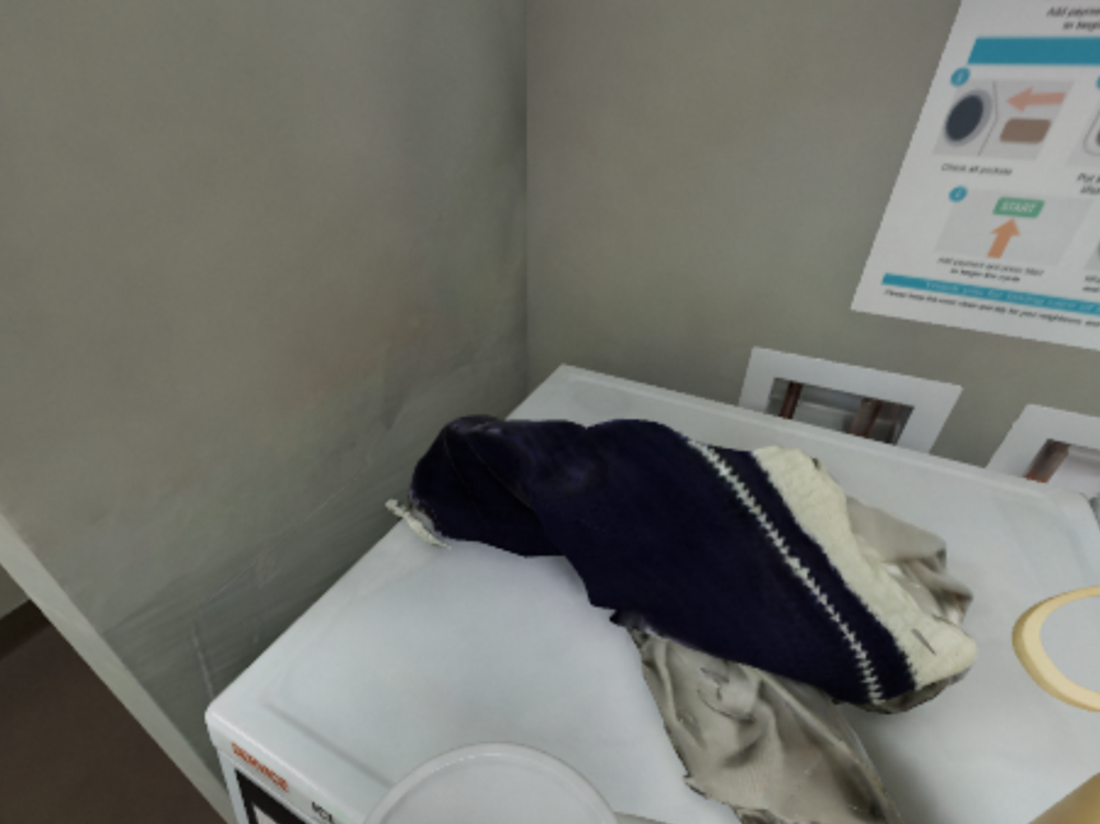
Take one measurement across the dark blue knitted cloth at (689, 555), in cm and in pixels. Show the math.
Real size ≈ 16.4 cm
Edge pixels: (661, 638), (727, 448)
Size in the image = √((727 − 661)² + (638 − 448)²) = 201 px
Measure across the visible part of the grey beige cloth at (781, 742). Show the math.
Real size ≈ 11.7 cm
Edge pixels: (690, 789), (840, 712)
Size in the image = √((840 − 690)² + (789 − 712)²) = 169 px
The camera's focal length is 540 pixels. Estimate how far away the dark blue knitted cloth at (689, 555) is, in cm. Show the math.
Distance from the camera = focal length × real size ÷ size in the image = 540 × 16.4 ÷ 201 = 44.1 cm
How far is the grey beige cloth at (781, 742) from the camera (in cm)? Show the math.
Distance from the camera = focal length × real size ÷ size in the image = 540 × 11.7 ÷ 169 = 37.4 cm
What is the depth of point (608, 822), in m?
0.085
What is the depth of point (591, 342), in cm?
98.5
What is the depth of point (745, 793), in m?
0.357
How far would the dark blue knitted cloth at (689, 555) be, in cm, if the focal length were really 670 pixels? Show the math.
Distance from the camera = focal length × real size ÷ size in the image = 670 × 16.4 ÷ 201 = 54.7 cm
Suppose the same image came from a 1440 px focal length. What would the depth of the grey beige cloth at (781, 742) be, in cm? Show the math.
Distance from the camera = focal length × real size ÷ size in the image = 1440 × 11.7 ÷ 169 = 99.7 cm
